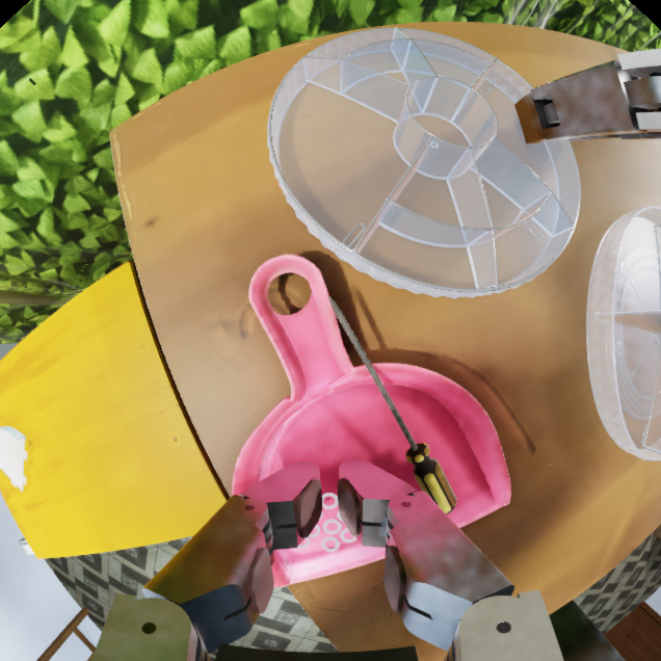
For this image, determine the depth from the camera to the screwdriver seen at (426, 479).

Roughly 6.7 inches.

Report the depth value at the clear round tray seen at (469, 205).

Roughly 6.9 inches.

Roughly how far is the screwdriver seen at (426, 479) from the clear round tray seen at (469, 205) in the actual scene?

Roughly 6.7 inches.

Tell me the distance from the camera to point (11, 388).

Roughly 11.5 inches.

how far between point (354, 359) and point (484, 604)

Roughly 6.0 inches.

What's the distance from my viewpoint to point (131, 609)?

Roughly 2.4 inches.

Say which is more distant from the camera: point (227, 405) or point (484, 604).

Point (227, 405).

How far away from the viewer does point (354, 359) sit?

Roughly 7.7 inches.

